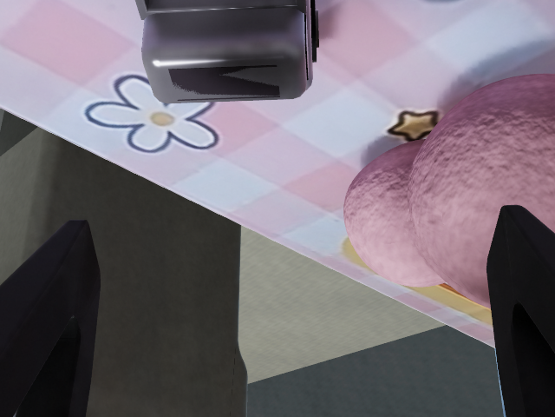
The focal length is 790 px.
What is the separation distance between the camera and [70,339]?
0.116 metres

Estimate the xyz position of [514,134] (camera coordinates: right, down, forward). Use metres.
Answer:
(0.055, -0.017, 0.183)

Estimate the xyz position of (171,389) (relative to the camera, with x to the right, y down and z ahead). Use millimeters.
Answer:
(-65, 111, 486)

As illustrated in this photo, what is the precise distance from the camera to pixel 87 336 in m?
0.120

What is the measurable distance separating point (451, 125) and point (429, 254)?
0.110 ft

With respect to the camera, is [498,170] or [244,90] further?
[498,170]

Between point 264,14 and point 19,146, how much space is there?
399 mm

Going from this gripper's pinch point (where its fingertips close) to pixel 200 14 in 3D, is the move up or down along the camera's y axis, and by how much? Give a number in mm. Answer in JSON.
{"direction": "up", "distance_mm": 43}

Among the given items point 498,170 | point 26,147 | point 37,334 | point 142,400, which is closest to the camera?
point 37,334

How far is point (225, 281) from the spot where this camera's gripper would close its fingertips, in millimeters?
431

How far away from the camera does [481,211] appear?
0.605 ft

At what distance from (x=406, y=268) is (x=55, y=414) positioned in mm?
132

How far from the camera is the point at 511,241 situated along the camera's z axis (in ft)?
0.373

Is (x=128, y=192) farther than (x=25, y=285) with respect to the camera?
Yes

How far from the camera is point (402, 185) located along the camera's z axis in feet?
0.719

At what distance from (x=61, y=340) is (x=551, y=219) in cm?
11.3

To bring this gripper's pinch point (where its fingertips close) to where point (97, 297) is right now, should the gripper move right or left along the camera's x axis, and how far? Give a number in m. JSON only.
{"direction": "left", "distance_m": 0.031}

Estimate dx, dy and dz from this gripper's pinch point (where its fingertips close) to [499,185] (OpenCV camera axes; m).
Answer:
(0.049, -0.010, 0.057)

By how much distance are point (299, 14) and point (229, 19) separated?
0.54 inches

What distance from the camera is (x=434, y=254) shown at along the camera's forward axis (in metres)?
0.202

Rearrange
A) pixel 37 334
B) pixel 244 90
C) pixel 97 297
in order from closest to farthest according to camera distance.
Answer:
pixel 37 334
pixel 97 297
pixel 244 90

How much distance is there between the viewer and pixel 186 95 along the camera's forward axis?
0.160 metres

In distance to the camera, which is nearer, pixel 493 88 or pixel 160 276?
pixel 493 88

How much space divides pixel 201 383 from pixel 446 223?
34.2cm

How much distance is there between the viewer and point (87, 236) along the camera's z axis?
4.74 inches

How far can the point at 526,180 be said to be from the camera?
0.587 ft

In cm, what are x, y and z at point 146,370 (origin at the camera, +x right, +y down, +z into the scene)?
(-7.9, 9.8, 47.8)
